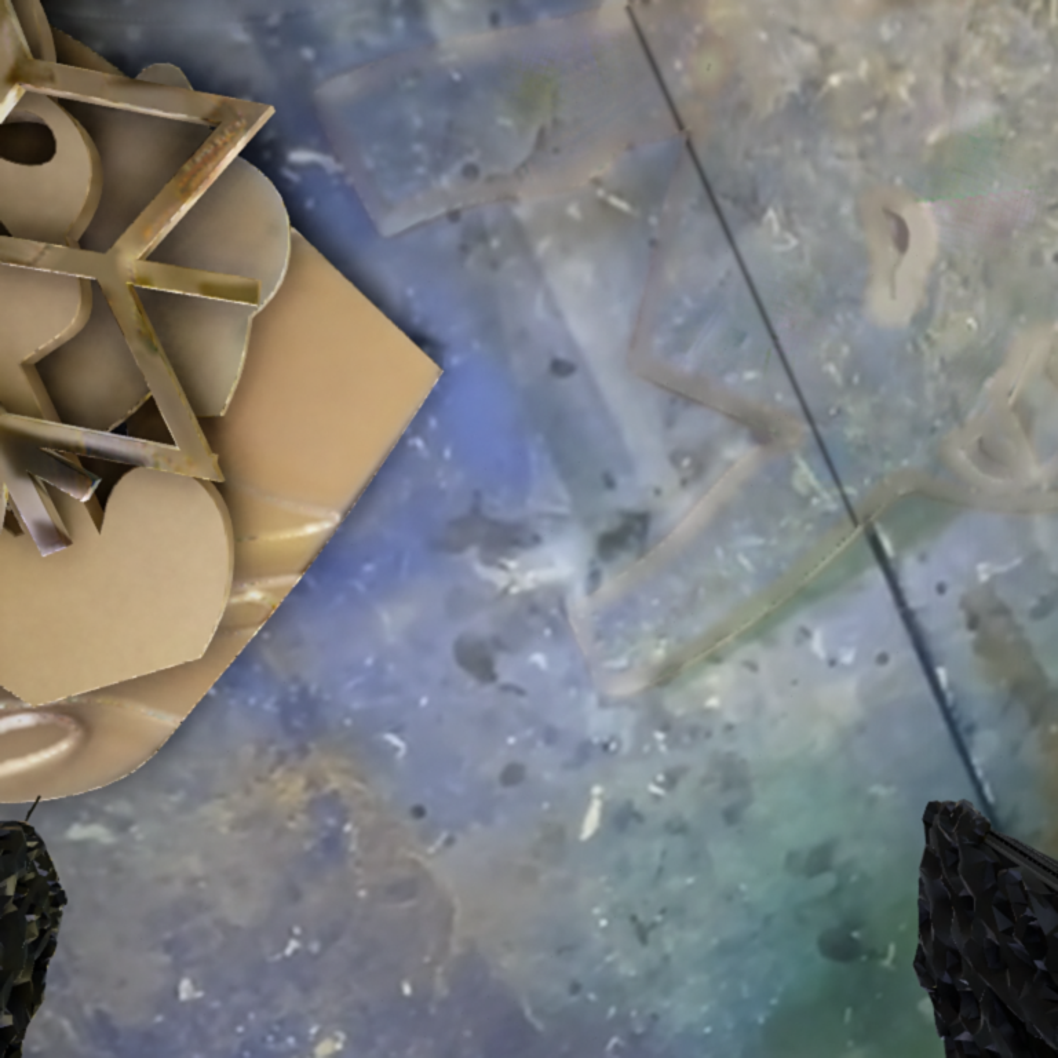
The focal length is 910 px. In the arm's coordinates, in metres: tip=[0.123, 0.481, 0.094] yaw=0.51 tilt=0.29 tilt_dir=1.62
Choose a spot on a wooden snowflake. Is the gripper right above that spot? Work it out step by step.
Wooden snowflake: at (25, 448)
Spot straight below the gripper: (421, 574)
Offset right in the picture ≈ -0.086 m
Offset up in the picture ≈ 0.035 m
Picture right, in the arm's axes = (cos(yaw), sin(yaw)) = (cos(0.51), sin(0.51)) = (0.873, 0.488)
Picture up, in the arm's axes = (-sin(yaw), cos(yaw)) = (-0.488, 0.873)
Move = offset right * picture right + offset up * picture up = -0.086 * (0.873, 0.488) + 0.035 * (-0.488, 0.873) = (-0.092, -0.011) m
Target = tip + move = (0.123, 0.481) + (-0.092, -0.011) = (0.031, 0.470) m
Distance to move = sqrt((-0.092)^2 + (-0.011)^2) = 0.093 m
Lined up (within 0.02 m)? 0.093 >= 0.02, so no
